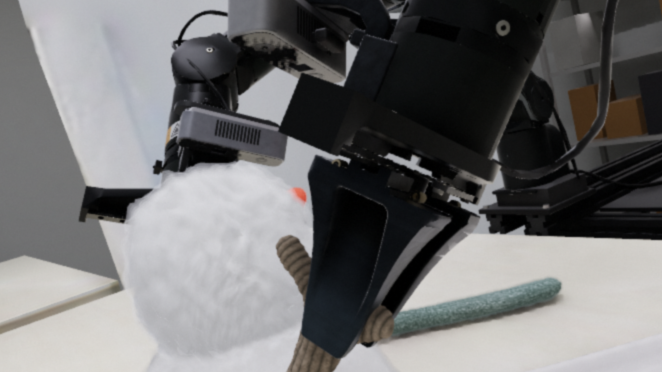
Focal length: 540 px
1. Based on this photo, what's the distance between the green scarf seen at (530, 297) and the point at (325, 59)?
35.6 centimeters
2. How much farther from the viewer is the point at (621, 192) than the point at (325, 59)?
58.7 centimeters
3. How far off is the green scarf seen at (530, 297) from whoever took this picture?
50.7 centimeters
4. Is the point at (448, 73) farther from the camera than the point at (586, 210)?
no
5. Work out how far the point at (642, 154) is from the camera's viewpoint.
101.1 centimeters
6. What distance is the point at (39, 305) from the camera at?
110.4 centimeters
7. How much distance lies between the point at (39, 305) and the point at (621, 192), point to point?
110.0 centimeters
